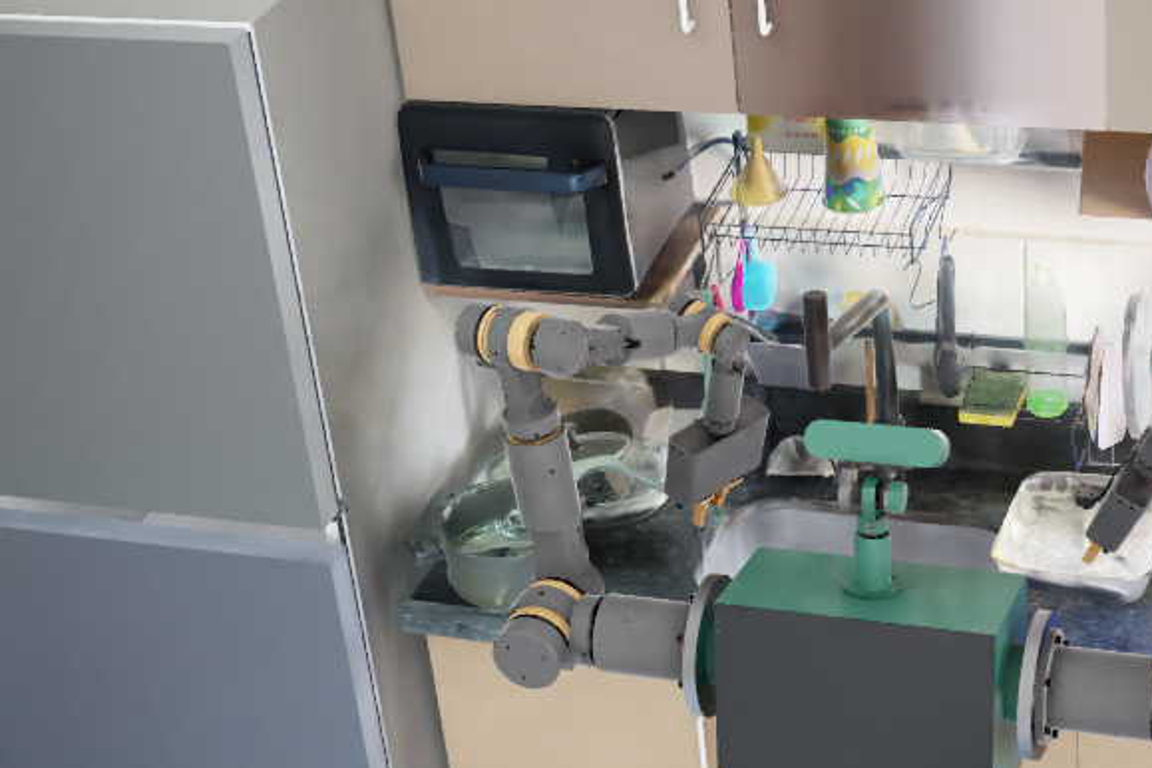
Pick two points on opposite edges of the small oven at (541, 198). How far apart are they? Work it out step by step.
Physical size ≈ 40.0 cm
Endpoints: (408, 193), (689, 205)
Size in pixels = √((689 − 408)² + (205 − 193)²) = 281 px
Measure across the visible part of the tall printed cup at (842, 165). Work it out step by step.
Physical size ≈ 7.3 cm
Endpoints: (823, 165), (878, 167)
Size in pixels = √((878 − 823)² + (167 − 165)²) = 55 px
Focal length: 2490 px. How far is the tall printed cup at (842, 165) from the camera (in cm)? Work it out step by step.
Distance from the camera = focal length × physical size / size in pixels = 2490 × 7.3 / 55 = 330.5 cm
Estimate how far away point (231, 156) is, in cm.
293.3
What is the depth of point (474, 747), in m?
3.577
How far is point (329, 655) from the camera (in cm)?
331.0
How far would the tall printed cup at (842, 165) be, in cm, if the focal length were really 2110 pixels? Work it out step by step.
Distance from the camera = focal length × physical size / size in pixels = 2110 × 7.3 / 55 = 280.1 cm
